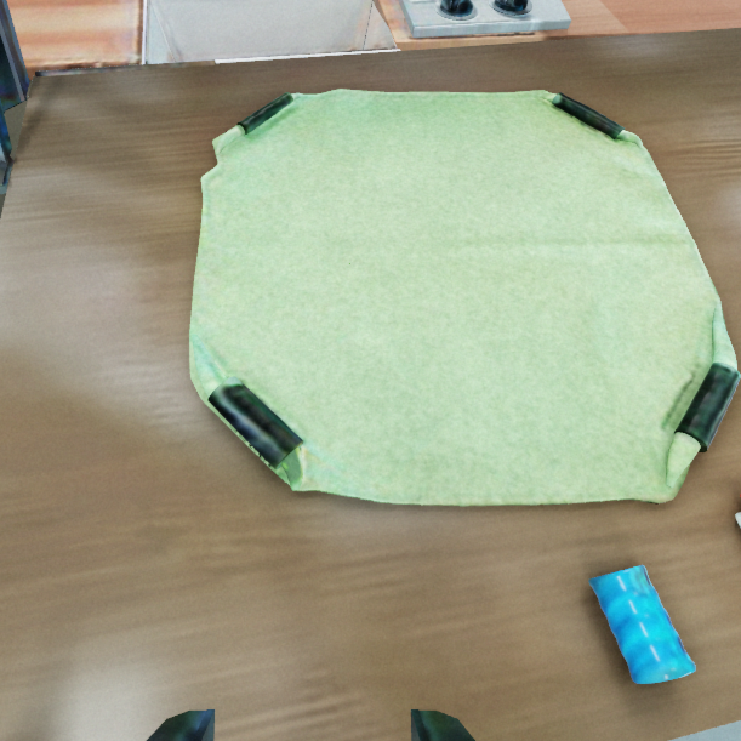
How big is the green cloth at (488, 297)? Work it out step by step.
Actual span ≈ 30.1 cm
Edge pixels: (193, 295), (720, 299)
Span in pixels = √((720 − 193)² + (299 − 295)²) = 527 px
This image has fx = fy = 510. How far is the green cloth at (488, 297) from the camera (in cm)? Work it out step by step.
Distance = focal length × actual span / span in pixels = 510 × 30.1 / 527 = 29.1 cm
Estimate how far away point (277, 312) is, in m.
0.282
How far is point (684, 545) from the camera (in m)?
0.223
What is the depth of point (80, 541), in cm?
21.8
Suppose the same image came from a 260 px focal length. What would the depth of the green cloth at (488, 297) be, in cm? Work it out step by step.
Distance = focal length × actual span / span in pixels = 260 × 30.1 / 527 = 14.9 cm
